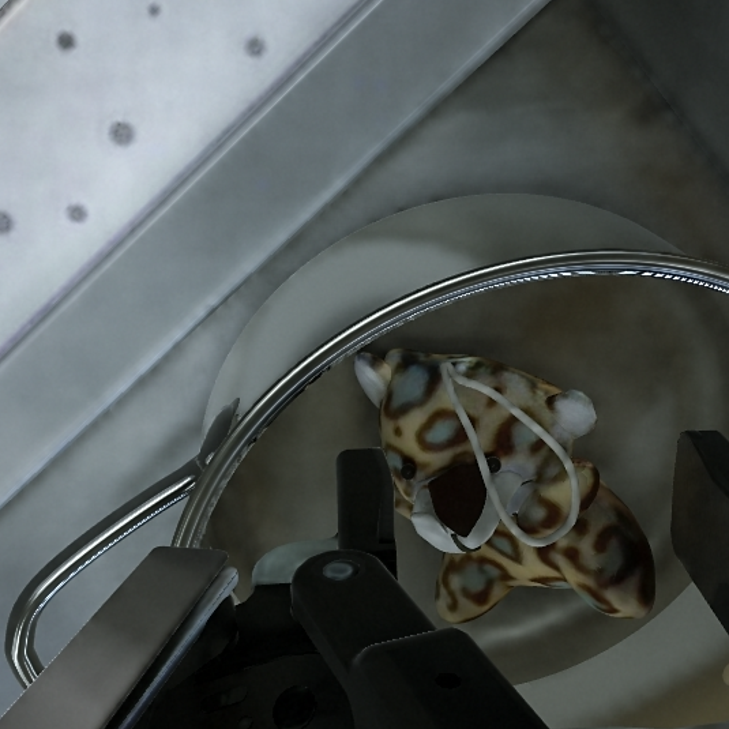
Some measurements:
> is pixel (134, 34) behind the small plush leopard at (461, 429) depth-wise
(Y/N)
N
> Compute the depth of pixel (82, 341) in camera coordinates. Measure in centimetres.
Somewhere near 13.1 cm.
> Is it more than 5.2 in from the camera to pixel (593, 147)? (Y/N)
Y
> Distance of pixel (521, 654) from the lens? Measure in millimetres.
It's about 246 mm away.
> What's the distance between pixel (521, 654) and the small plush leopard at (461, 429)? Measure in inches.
My estimate is 3.2 in.
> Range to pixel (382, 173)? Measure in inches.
It's roughly 7.8 in from the lens.
